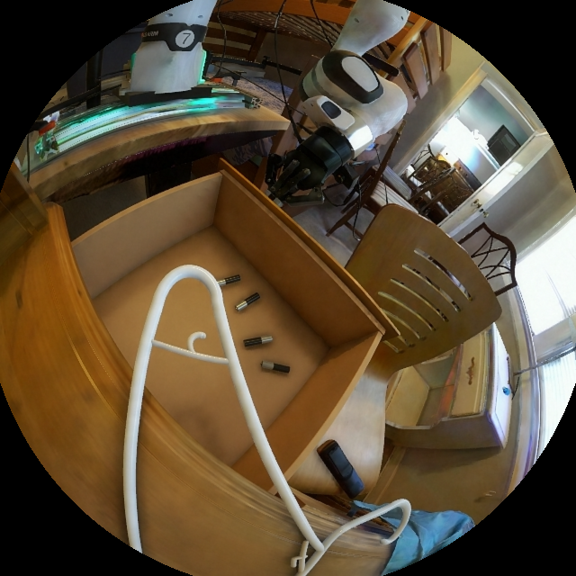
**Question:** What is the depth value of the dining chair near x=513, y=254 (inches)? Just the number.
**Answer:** 26.0

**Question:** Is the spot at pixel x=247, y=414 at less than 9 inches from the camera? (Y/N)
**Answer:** Y

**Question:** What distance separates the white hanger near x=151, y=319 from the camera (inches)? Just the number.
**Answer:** 4.2

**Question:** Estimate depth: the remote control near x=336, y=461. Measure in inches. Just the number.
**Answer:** 15.2

